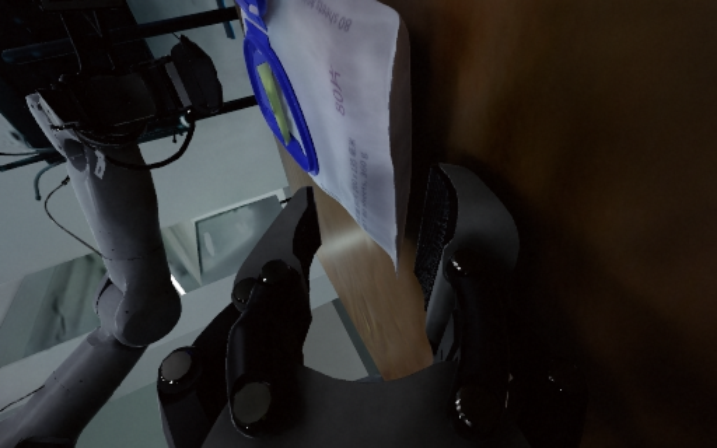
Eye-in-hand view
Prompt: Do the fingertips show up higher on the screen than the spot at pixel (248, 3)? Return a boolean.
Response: False.

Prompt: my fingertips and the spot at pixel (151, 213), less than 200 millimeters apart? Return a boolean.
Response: false

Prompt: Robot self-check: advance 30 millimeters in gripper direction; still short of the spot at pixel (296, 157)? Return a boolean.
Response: true

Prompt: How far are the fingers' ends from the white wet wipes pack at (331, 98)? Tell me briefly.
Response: 40 millimeters, roughly.

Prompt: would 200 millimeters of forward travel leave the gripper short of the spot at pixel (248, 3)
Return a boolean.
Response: false

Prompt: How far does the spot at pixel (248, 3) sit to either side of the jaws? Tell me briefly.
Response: Something like 68 millimeters left.

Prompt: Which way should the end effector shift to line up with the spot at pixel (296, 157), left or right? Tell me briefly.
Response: My answer: left.

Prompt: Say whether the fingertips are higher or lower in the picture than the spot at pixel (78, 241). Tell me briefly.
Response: The fingertips are higher in the picture.

